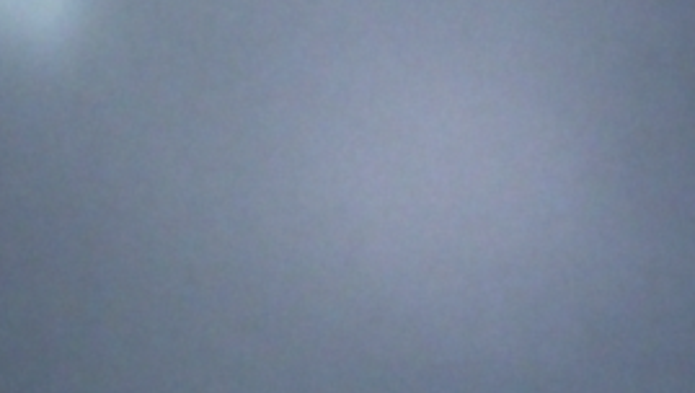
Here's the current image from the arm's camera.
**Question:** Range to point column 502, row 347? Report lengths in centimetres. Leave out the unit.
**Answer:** 120.3

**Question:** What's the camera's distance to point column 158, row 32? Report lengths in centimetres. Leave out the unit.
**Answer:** 103.1

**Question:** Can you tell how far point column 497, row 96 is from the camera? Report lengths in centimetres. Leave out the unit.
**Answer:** 104.6

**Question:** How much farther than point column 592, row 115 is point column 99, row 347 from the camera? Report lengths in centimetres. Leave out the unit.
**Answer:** 18.2

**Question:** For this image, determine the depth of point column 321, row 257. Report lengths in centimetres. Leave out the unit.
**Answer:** 115.3

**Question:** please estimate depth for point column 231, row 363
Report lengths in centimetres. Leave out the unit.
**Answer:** 123.4

